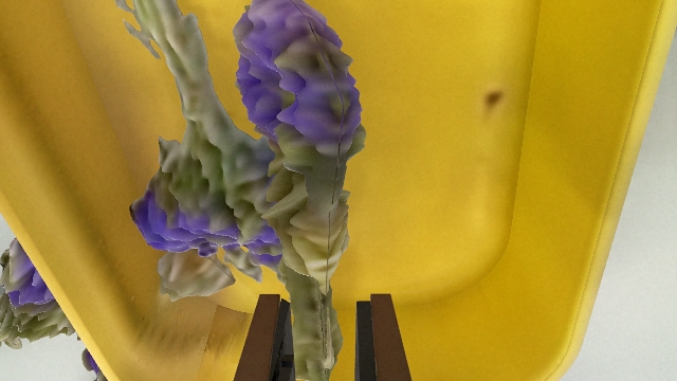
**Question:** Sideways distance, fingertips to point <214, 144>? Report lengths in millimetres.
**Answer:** 36 to the left

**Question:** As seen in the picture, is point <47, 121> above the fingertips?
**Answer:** yes

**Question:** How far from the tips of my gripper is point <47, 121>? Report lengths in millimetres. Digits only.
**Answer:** 101

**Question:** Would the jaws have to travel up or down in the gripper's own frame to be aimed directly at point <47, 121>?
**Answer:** up

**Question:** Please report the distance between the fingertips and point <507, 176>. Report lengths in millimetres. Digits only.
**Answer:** 114

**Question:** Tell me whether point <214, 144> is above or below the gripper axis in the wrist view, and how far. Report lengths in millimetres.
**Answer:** 16 up

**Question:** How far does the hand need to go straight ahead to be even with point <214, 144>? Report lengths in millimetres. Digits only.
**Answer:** 68

